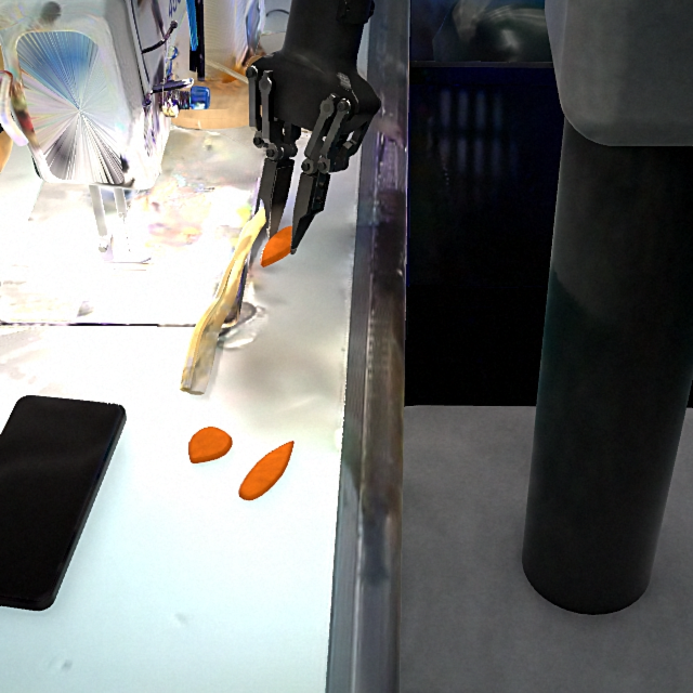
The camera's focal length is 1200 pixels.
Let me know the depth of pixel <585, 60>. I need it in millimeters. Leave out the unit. 761
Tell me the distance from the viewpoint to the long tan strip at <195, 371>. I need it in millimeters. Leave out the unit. 804
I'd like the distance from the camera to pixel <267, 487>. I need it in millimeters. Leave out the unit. 726
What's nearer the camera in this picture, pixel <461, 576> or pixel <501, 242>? pixel <461, 576>
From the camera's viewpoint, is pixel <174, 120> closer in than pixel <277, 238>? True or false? False
